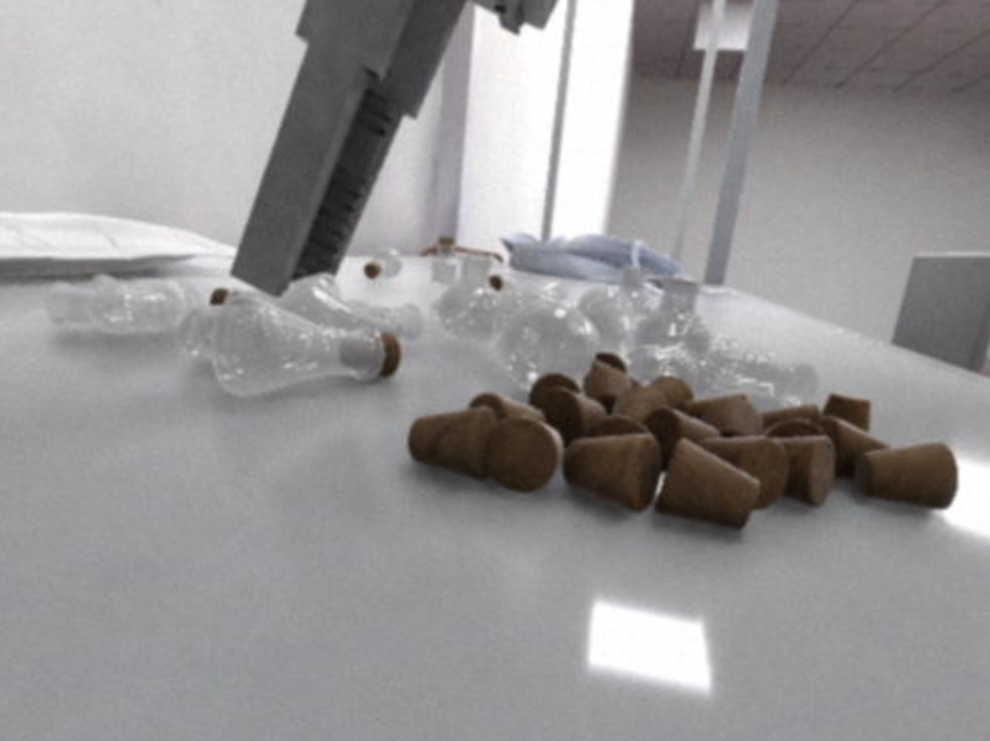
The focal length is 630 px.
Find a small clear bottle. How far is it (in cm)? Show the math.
Location: (554, 322)
Opposite edges: (499, 350), (595, 335)
Size in the image = sqrt((595 - 499)^2 + (350 - 335)^2) = 97 px
Actual size ≈ 1.8 cm
Depth = focal length * actual size / size in the image = 630 * 1.8 / 97 = 11.7 cm
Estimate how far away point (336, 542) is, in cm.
5.9
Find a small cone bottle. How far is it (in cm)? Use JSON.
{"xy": [257, 338], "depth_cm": 9.7}
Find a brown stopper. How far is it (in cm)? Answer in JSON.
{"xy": [801, 483], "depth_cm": 7.8}
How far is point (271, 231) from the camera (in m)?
0.149
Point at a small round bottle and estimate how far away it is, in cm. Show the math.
Location: (461, 303)
Opposite edges: (462, 343), (478, 254)
Size in the image = sqrt((478 - 462)^2 + (343 - 254)^2) = 90 px
Actual size ≈ 2.4 cm
Depth = focal length * actual size / size in the image = 630 * 2.4 / 90 = 16.8 cm
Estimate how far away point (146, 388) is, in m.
0.102
